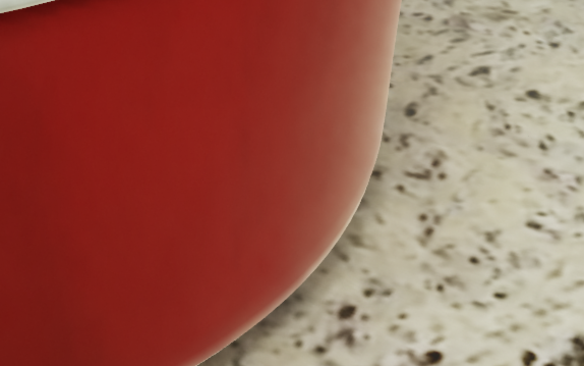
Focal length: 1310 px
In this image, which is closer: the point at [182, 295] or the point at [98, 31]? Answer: The point at [98, 31] is closer to the camera.
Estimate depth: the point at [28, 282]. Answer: The point at [28, 282] sits about 27.0 cm away.
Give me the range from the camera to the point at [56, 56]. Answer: Roughly 23.6 cm.
